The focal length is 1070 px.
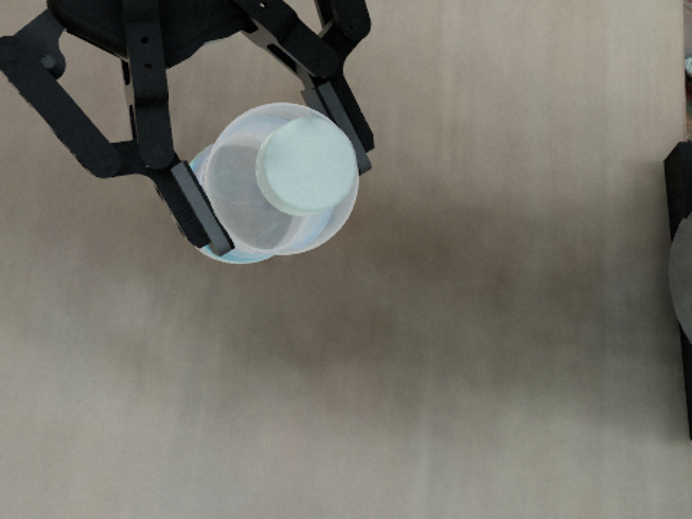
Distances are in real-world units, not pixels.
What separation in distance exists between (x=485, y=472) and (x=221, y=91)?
26.9 cm

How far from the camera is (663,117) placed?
65.4 centimetres

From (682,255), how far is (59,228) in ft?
1.13

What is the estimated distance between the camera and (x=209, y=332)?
0.58 m

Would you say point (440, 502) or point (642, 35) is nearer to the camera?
point (440, 502)

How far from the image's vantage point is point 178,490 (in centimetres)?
55.1

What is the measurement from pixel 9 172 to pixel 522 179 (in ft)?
0.97

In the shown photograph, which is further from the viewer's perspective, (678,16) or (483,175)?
(678,16)

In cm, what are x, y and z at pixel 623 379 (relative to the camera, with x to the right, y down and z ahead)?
(15.4, 6.7, 59.1)

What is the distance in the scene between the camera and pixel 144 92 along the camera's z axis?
14.71 inches

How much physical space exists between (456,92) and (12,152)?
263 mm

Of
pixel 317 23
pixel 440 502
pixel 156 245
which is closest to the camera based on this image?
pixel 440 502

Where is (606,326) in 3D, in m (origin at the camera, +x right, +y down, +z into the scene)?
(0.147, 0.038, 0.601)

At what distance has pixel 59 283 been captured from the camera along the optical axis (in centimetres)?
58.6

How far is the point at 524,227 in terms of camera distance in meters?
0.62

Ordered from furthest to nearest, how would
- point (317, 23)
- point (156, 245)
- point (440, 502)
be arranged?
point (317, 23) > point (156, 245) > point (440, 502)

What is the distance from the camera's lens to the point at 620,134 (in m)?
0.65

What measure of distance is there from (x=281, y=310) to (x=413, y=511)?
129 mm

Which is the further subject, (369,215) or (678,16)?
(678,16)

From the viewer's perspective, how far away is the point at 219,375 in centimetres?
57.4

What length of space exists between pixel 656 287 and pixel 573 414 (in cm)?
9.3

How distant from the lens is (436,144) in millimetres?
635

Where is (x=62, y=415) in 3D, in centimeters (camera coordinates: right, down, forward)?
(-14.8, 8.2, 56.0)
